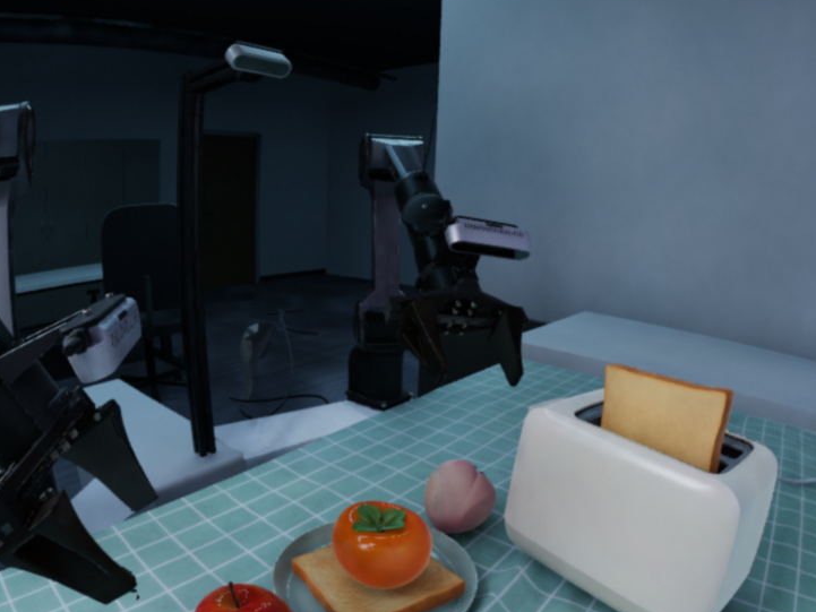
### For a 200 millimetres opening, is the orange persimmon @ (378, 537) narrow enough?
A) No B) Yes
B) Yes

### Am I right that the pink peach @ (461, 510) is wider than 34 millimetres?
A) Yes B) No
A) Yes

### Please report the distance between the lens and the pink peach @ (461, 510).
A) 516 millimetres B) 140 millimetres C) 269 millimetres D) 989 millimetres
A) 516 millimetres

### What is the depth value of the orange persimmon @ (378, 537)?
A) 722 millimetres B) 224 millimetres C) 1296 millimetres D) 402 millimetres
D) 402 millimetres

